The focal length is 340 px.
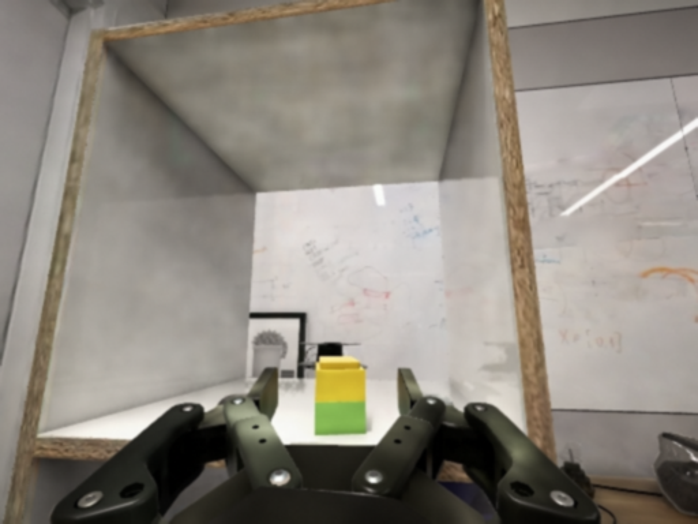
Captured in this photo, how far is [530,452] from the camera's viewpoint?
10.9 centimetres

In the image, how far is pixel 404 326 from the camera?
1266mm

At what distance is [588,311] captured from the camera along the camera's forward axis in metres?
1.190

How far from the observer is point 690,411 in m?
1.091

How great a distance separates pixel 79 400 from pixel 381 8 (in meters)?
0.348

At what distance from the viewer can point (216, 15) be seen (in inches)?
10.18

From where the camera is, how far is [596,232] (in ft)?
4.062

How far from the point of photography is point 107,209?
26.9 centimetres

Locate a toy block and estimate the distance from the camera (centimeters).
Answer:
(341,373), 21.9 centimeters

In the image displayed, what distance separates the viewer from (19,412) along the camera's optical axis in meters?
1.050

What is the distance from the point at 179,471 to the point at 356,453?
0.240ft

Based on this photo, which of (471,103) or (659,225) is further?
(659,225)

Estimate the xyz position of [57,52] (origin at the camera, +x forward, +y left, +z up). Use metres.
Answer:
(1.303, 1.105, 0.794)

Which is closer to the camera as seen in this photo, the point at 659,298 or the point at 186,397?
the point at 186,397

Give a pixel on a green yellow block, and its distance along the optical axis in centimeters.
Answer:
[326,418], 21.3 centimeters

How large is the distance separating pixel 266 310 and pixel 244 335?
2.873ft

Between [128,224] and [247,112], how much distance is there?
161 millimetres

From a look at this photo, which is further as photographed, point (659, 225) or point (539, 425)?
point (659, 225)

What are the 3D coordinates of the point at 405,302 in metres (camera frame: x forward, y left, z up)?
(1.283, -0.211, -0.150)
